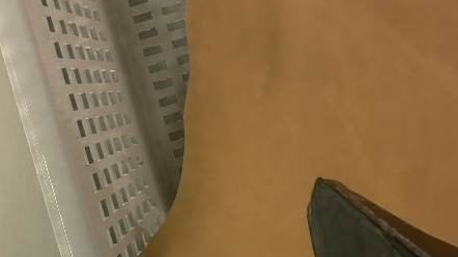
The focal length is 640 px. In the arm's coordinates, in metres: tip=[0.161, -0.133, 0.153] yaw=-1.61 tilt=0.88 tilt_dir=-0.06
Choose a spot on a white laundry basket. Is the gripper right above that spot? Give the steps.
White laundry basket: pixel (40, 92)
Where the gripper would land: (140, 142)
Offset right in the image ≈ -0.035 m
Offset up in the image ≈ 0.021 m
Image right, in the arm's axes = (cos(yaw), sin(yaw)) = (cos(-1.61), sin(-1.61)) = (-0.039, -0.999)
Image up, in the arm's axes = (-sin(yaw), cos(yaw)) = (0.999, -0.039)
Move = offset right × image right + offset up × image up = -0.035 × (-0.039, -0.999) + 0.021 × (0.999, -0.039) = (0.022, 0.034) m
Goal = tip + move = (0.161, -0.133) + (0.022, 0.034) = (0.183, -0.099) m
Distance to move = √(0.022² + 0.034²) = 0.040 m
Lined up (within 0.02 m)? 0.040 ≥ 0.02, so no
